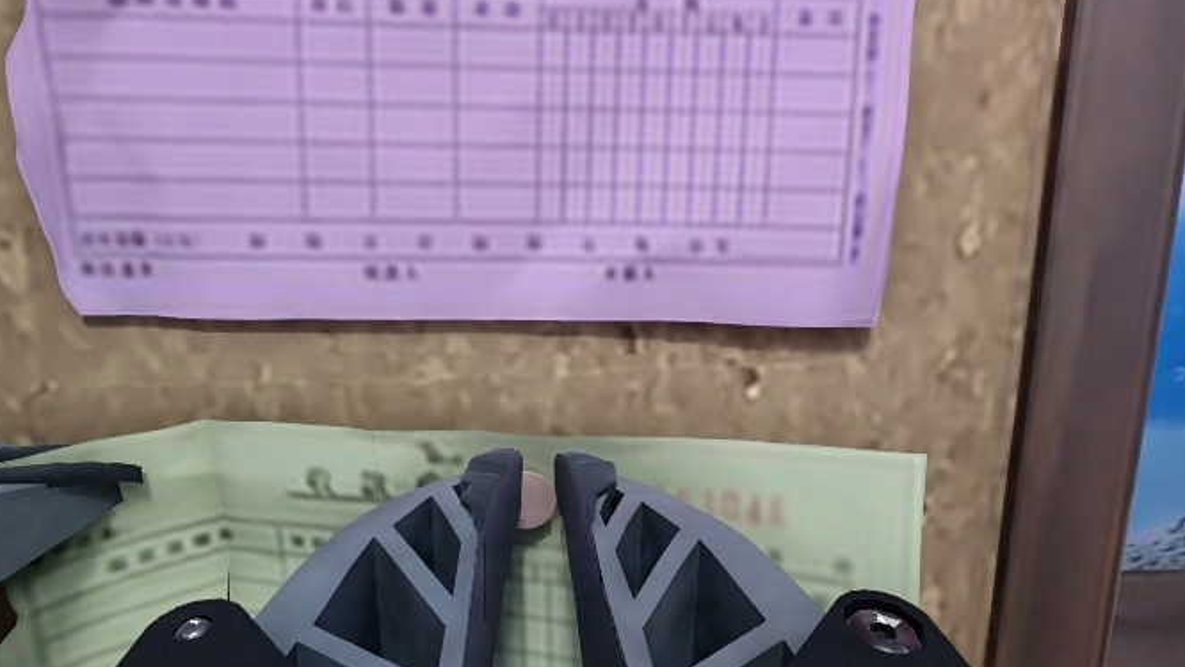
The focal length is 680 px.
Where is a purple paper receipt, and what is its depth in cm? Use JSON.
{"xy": [641, 84], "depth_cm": 13.1}
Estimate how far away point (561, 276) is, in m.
0.136
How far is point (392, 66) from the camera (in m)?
0.128
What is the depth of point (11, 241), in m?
0.133
